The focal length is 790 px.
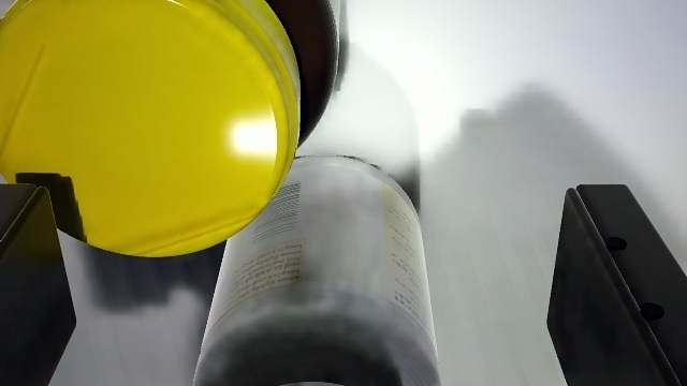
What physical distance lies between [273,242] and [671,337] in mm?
125

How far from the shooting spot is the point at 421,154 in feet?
0.73

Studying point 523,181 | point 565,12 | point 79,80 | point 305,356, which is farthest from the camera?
point 523,181

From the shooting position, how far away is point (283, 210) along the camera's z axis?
19.7cm

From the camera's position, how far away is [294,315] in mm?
161

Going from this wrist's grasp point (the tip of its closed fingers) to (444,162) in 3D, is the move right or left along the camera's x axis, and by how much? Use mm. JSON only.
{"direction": "right", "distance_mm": 33}

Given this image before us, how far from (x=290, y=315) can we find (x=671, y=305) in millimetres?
98

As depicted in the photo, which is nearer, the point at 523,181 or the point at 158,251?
the point at 158,251

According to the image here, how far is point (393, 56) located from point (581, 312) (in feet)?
0.43

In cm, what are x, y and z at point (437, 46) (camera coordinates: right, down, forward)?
(2.5, -3.8, 20.6)

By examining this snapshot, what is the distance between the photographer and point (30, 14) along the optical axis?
3.54 inches

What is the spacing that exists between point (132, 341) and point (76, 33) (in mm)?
186

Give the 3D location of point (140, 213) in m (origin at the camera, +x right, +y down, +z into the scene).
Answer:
(-0.027, 0.003, 0.103)

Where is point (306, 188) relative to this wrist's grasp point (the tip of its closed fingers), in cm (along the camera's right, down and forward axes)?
(-0.6, -0.7, 10.1)

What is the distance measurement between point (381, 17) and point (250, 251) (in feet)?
0.23

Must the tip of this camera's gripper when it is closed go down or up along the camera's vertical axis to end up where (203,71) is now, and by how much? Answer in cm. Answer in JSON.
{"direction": "up", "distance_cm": 2.0}

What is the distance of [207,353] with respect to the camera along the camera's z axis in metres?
0.17

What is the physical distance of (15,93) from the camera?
0.310 ft

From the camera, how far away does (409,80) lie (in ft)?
0.69

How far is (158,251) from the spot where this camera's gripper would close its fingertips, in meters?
0.02

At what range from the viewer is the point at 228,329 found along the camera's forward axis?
16.6 cm

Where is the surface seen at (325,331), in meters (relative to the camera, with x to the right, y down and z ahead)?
(-0.004, 0.028, 0.159)

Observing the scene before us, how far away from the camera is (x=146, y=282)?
24.7cm

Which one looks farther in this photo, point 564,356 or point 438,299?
point 438,299

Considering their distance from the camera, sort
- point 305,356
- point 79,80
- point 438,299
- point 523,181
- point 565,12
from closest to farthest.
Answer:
1. point 79,80
2. point 305,356
3. point 565,12
4. point 523,181
5. point 438,299

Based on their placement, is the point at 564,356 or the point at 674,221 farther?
the point at 674,221
